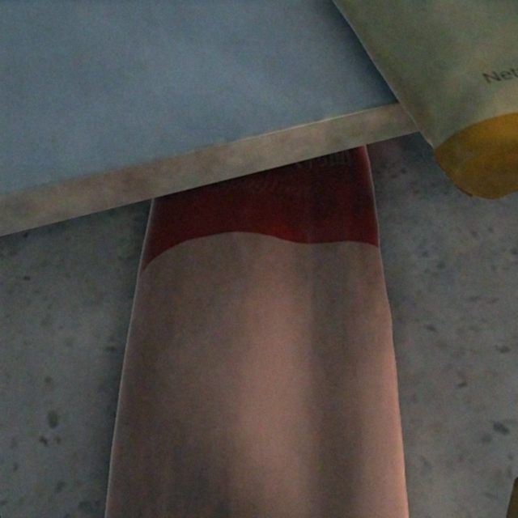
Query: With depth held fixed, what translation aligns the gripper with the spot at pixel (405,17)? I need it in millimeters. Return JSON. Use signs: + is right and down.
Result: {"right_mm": 37, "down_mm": -88}
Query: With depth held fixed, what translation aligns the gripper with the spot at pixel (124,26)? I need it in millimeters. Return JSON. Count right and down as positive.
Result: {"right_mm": -38, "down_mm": -89}
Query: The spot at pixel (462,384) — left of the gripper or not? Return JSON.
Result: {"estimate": false}
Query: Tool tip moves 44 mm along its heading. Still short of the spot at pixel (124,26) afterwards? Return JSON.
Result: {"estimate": true}
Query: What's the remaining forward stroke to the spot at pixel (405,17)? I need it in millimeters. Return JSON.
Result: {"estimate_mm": 62}
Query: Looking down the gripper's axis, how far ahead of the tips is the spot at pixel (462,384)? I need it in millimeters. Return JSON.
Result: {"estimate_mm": 65}
